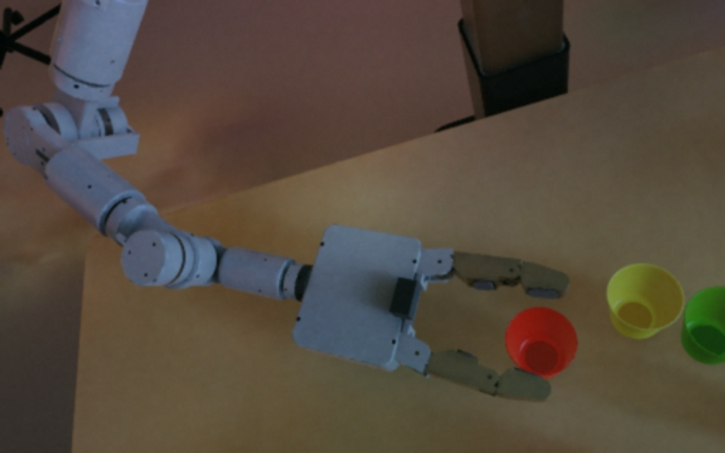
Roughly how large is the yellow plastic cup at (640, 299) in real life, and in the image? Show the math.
True size ≈ 8.1 cm
Edges: (610, 314), (678, 281)
Apparent size = √((678 − 610)² + (314 − 281)²) = 76 px
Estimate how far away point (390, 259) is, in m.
0.670
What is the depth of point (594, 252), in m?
0.756
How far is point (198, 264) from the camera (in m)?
0.693
